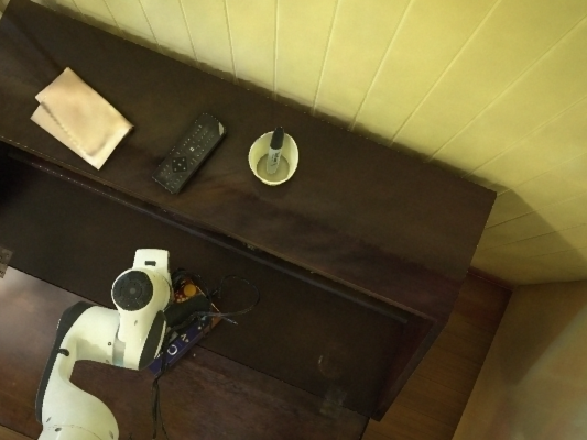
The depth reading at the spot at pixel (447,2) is 2.5 ft.
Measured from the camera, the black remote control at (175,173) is 4.1 ft away.
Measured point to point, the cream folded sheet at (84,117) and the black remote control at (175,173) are 0.7 ft apart.
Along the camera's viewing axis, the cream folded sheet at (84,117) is 4.2 ft out.
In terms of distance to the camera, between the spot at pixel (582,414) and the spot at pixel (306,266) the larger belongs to the spot at pixel (582,414).
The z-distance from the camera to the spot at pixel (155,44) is 4.4 ft.
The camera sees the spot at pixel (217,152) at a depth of 4.2 ft.
